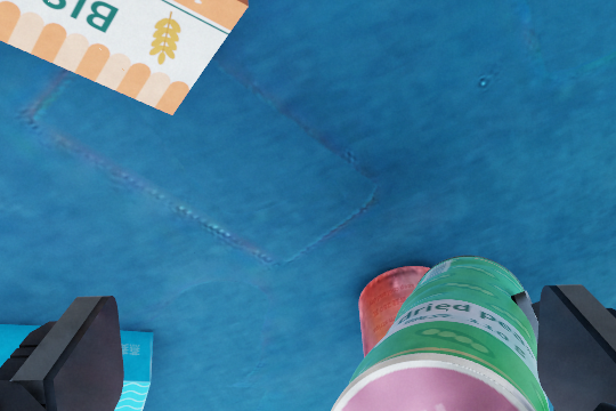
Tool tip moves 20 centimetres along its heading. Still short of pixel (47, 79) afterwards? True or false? True.
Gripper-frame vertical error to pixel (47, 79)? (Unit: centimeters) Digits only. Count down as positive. -2.1
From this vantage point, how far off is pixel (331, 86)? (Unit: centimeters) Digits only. 48.7
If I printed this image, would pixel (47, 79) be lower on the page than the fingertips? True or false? False.
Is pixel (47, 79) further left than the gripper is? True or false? True.
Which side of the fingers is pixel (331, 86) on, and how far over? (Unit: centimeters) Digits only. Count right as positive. 1.2
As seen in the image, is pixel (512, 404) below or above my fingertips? Below.
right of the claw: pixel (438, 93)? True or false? True.
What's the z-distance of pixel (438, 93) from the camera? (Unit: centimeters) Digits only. 50.4
